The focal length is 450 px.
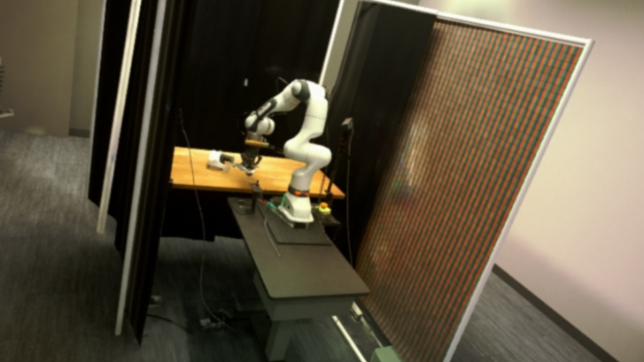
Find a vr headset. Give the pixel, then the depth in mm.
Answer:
[217, 163], 2801 mm

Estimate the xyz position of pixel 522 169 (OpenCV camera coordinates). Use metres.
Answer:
(0.952, -0.055, 2.114)

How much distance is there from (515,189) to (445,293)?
716 millimetres

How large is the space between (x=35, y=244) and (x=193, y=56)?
5.459ft

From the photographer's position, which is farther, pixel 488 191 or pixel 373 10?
pixel 373 10

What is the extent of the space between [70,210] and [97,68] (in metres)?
1.13

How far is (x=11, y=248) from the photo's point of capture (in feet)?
9.74

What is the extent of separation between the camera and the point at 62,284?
2778 millimetres

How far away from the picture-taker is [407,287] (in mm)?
2751

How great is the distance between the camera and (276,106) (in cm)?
248.3

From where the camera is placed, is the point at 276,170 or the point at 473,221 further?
the point at 276,170

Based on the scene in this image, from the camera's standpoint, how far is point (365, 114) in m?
3.06

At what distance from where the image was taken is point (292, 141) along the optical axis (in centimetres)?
234.2

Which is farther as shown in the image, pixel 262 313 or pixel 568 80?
pixel 262 313

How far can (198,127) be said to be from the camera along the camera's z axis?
3.28 m

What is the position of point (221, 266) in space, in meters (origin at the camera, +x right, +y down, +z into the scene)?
(-0.759, 0.647, 3.386)

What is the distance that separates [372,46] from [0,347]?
2707 millimetres

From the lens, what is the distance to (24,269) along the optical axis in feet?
9.23
